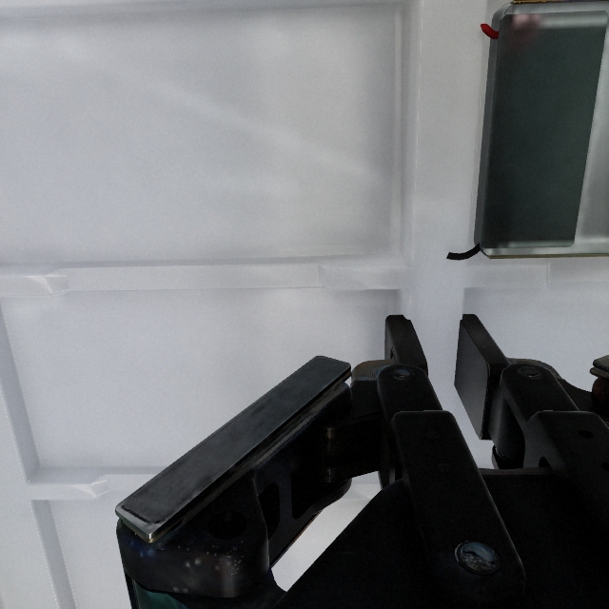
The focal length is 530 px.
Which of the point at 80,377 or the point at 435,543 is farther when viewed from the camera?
the point at 80,377

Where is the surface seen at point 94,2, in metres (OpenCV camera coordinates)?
(-0.052, -0.075, 0.132)

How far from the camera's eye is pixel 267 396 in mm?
109

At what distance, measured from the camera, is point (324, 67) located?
143 millimetres

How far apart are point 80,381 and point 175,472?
0.106 metres

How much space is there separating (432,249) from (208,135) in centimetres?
7.1

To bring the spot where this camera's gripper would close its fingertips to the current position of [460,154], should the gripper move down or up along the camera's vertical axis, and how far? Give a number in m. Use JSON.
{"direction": "up", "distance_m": 0.052}

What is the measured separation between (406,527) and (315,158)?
103 mm

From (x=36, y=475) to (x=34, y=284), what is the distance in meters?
0.074

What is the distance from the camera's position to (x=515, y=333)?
0.168 metres

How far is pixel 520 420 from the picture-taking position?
0.110 meters

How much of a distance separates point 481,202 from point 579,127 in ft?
0.096

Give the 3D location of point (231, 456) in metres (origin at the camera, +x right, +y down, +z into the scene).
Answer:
(-0.013, 0.026, 0.092)

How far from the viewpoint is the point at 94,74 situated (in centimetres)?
14.5

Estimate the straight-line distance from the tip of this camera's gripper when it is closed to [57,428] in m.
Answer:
0.131

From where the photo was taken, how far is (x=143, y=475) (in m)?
0.189

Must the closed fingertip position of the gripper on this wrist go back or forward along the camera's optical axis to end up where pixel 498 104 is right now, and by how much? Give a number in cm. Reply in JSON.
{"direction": "back", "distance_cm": 3.5}

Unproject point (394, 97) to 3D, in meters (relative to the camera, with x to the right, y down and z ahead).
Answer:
(0.024, -0.056, 0.145)

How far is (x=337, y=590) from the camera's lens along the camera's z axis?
73 mm

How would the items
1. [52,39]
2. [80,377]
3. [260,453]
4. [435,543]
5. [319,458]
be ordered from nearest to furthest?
[435,543] < [260,453] < [319,458] < [52,39] < [80,377]

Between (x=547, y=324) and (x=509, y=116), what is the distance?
6.7 centimetres

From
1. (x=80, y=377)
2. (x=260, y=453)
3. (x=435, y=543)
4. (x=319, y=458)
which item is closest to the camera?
(x=435, y=543)

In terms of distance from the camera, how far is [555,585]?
0.073 metres

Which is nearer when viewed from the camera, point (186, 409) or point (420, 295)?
point (420, 295)

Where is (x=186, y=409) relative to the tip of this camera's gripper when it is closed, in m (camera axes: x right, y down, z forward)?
(-0.080, 0.024, 0.013)

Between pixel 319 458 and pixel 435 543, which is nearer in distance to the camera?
pixel 435 543

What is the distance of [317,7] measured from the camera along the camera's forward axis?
0.137 meters
